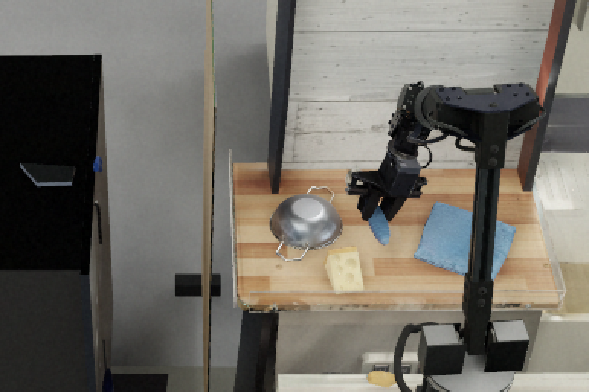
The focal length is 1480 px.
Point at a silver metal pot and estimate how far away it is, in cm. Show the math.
Location: (296, 215)
Edges: (275, 237), (335, 210)
Size in pixels = sqrt((335 - 275)**2 + (237 - 210)**2) = 66 px
Actual size ~ 8.4 cm
Distance from the camera = focal length * actual size / size in pixels = 1480 * 8.4 / 66 = 188.4 cm
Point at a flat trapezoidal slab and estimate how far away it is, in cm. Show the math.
Location: (35, 171)
Edges: (27, 174), (73, 177)
Size in pixels = sqrt((73 - 27)**2 + (177 - 174)**2) = 46 px
Actual size ~ 6.1 cm
Distance from the camera = focal length * actual size / size in pixels = 1480 * 6.1 / 46 = 196.3 cm
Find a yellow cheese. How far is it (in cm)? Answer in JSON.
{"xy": [347, 273], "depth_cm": 180.8}
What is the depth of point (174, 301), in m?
2.506
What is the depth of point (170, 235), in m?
2.619
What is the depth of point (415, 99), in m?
1.657
